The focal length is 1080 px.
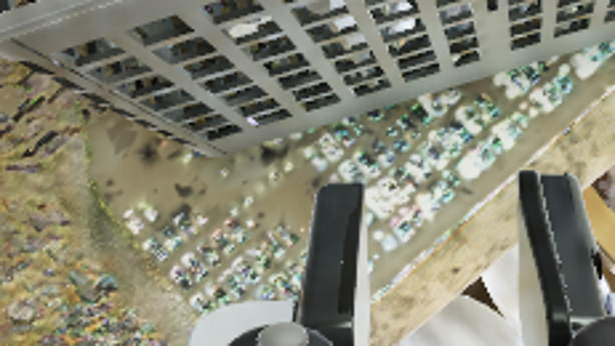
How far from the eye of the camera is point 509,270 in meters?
0.404

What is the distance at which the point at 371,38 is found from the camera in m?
0.244

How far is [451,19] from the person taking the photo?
0.248 m

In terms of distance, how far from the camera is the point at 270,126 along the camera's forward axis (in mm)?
302

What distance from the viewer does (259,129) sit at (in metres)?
0.302

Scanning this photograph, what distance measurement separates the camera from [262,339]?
0.109 m

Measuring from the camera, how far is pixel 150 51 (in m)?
0.217

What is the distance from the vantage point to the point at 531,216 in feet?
0.437
